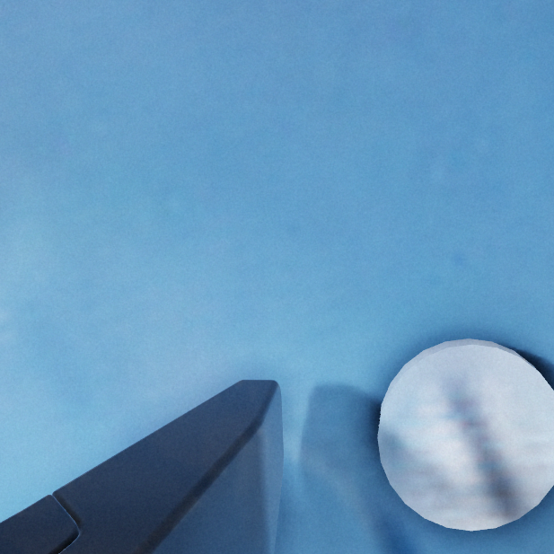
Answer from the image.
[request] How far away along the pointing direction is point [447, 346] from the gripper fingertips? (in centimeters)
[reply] Close to 0.6 cm.
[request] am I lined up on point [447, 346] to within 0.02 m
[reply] Yes
